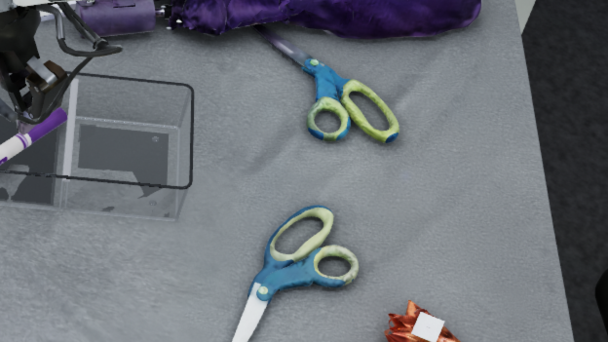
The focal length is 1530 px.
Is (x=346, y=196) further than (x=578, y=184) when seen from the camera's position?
No

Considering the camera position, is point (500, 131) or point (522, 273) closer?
point (522, 273)

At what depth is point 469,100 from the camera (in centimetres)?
154.7

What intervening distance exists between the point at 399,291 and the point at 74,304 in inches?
11.49

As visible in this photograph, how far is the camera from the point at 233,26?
1.504m

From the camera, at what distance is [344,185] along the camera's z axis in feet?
4.741

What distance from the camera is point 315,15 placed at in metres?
1.547

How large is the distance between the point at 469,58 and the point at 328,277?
0.341 m

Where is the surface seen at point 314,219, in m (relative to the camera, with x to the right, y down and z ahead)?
(0.009, 0.045, 1.412)

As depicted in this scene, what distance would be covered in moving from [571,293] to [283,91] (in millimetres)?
979

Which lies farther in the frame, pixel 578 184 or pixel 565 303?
pixel 578 184

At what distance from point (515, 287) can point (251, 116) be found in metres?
0.300

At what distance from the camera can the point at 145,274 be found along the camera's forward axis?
4.382 ft

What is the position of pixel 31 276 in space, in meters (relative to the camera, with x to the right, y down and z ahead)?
(-0.234, 0.091, 1.309)

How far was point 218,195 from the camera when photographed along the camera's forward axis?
1409 mm

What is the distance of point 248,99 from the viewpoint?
4.896ft

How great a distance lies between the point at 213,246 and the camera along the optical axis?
137.1 cm
